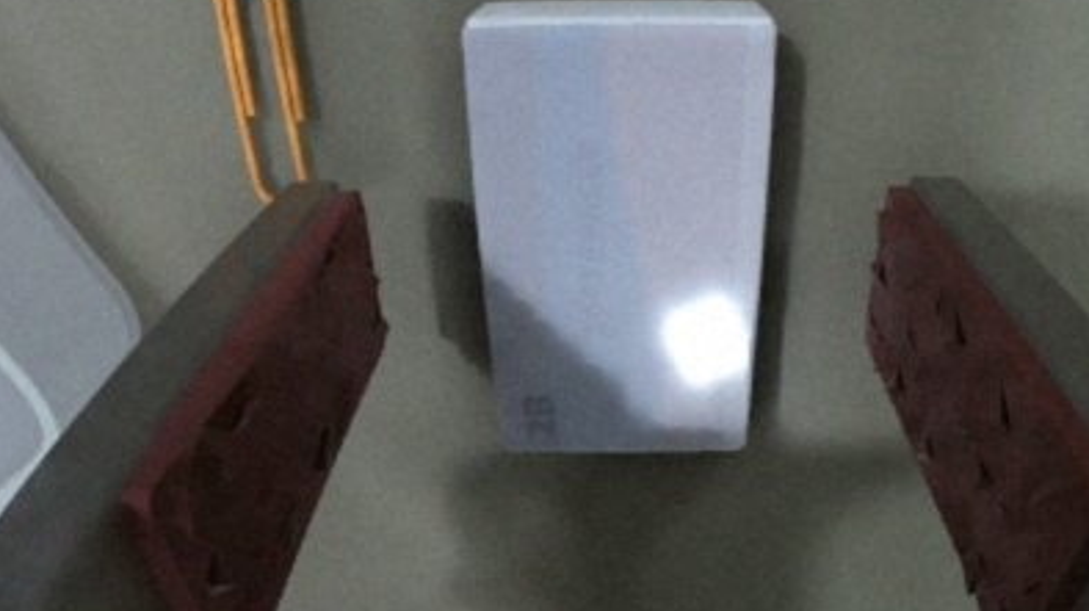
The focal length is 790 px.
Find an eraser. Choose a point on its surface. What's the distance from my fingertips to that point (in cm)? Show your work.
Where the fingertips would meet: pixel (623, 265), depth: about 7.2 cm
Eraser: pixel (648, 150), depth: about 7.4 cm
Forward = object depth - fingertip depth = 7.4 - 7.2 = 0.2 cm
Right of the fingertips: about 0.2 cm
Down from the fingertips: about -1.1 cm
Total distance = sqrt(forward^2 + right^2 + down^2) = sqrt(0.2^2 + 0.2^2 + (-1.1)^2) = 1.1 cm
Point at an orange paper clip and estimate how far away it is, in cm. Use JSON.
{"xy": [288, 103], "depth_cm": 7.8}
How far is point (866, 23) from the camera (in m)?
0.078
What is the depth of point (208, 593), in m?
0.038
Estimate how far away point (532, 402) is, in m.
0.087
